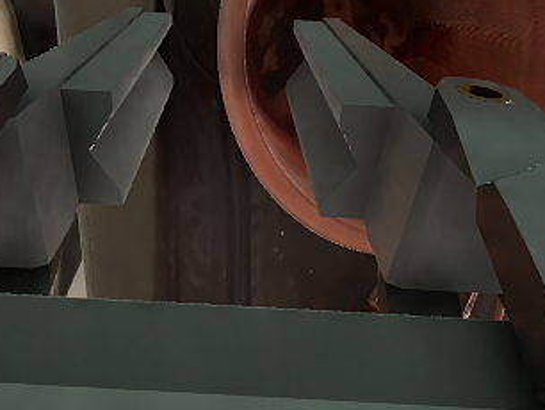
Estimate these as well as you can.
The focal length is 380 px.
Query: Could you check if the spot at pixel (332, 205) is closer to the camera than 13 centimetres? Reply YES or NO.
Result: YES
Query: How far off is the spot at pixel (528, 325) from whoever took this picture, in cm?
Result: 2.5 centimetres
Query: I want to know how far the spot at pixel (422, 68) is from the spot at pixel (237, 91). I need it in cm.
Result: 12.1 centimetres
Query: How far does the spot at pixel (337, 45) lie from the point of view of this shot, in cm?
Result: 8.0 centimetres
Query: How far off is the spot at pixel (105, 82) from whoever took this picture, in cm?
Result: 5.3 centimetres
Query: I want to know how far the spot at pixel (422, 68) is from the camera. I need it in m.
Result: 0.181 metres
